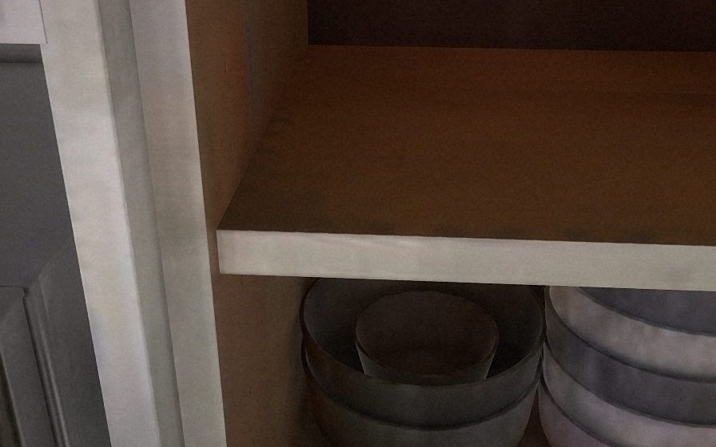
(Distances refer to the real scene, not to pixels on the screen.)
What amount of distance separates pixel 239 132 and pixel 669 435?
31.9cm

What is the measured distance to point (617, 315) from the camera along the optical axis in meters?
0.449

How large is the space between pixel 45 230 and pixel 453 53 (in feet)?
1.003

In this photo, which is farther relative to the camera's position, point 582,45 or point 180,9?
point 582,45

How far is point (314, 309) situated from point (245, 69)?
27.4 cm

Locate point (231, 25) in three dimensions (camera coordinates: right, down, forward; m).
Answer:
(-0.050, -0.079, 0.309)

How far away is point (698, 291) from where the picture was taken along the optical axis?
418 mm

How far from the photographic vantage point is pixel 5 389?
302 mm

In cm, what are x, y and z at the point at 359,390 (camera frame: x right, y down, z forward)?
(0.1, 10.6, 49.3)

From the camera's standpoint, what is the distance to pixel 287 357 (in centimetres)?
50.0

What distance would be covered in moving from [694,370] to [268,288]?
0.812 ft

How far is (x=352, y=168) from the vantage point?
34.5 cm

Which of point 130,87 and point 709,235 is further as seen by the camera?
point 709,235

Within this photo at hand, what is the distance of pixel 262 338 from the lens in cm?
40.3

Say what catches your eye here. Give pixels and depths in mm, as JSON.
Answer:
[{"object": "stacked bowl", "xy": [618, 417], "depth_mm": 476}]

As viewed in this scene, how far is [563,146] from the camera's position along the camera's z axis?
14.70 inches

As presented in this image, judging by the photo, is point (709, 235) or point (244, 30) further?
point (244, 30)

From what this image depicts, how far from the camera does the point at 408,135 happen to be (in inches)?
15.22
